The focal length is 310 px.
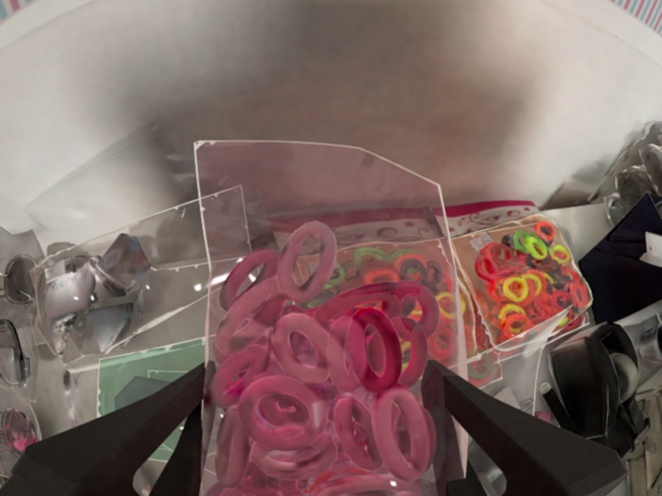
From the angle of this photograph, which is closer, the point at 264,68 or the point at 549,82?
the point at 264,68

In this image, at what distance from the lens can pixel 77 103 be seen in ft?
0.372

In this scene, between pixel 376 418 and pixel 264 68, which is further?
pixel 264 68

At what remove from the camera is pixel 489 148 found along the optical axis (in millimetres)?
209

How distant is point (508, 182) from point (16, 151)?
379 mm

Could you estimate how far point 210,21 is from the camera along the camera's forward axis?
0.104 metres

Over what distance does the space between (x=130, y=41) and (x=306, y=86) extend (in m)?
0.091

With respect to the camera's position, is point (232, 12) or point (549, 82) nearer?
point (232, 12)

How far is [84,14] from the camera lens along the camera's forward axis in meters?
0.079

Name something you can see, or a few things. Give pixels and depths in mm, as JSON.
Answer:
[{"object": "bagged silvery bow", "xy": [145, 257], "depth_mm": 142}, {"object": "black tape dispenser", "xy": [610, 375], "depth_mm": 139}]

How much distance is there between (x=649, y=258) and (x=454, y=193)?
0.168 m

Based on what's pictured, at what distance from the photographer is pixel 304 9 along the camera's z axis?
0.110m

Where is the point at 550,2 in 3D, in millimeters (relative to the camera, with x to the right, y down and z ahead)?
(122, -136, 106)

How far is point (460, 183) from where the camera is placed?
0.794 feet

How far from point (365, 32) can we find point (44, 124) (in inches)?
7.03

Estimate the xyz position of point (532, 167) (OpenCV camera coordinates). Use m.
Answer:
(0.182, -0.073, 0.238)

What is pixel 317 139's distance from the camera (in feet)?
0.588

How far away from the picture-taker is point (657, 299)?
140 millimetres
